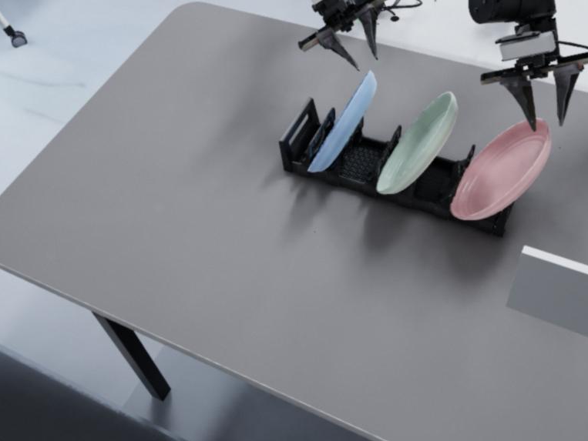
### Can you estimate how far the blue plate located at (357,106) is from the green plate located at (397,170)?
approximately 17.1 centimetres

### What's the depth of the green plate located at (397,170) in this frame?
approximately 118.9 centimetres

### How far is the blue plate located at (357,106) from where the picture was taken?
approximately 106.9 centimetres

### Estimate depth: the pink plate located at (493,182).
approximately 110.4 centimetres

### At what distance from the camera does the point at (151,118) appear?
approximately 136.9 centimetres

### Tell me how far into the scene the point at (416,145) sits, measured from the camera.
approximately 118.9 centimetres

### What's the camera depth reading for the point at (203,234)?
approximately 117.9 centimetres

### how far away is the point at (203,234) from the pink plate located at (493,182)
approximately 49.1 centimetres

